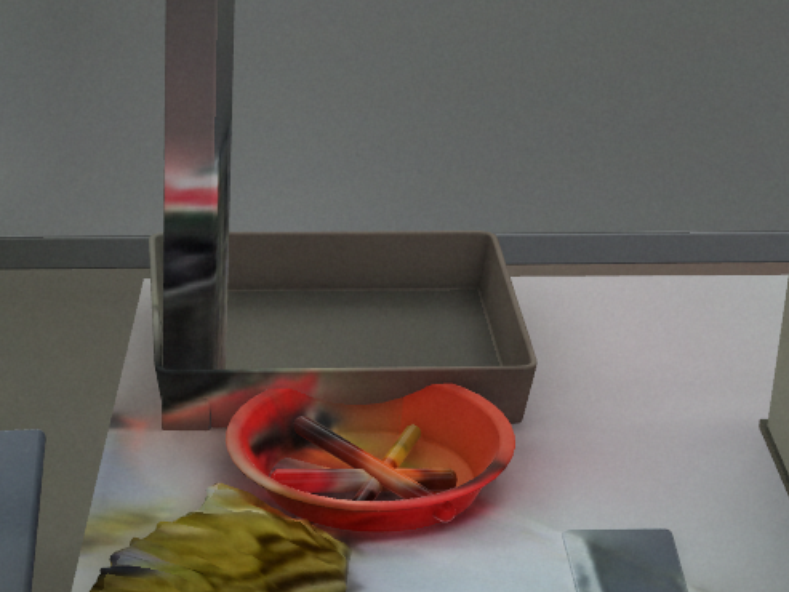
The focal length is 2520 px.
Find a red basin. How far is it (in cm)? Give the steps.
Location: (402, 440)
Edges: (233, 463), (513, 455)
Apparent size = sqrt((513 - 233)**2 + (463 - 455)**2) = 280 px
Real size ~ 19.2 cm
Distance from the camera = focal length * real size / apparent size = 2520 * 19.2 / 280 = 172.8 cm
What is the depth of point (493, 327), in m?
1.96
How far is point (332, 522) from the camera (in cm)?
169.8
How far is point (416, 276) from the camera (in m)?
2.01
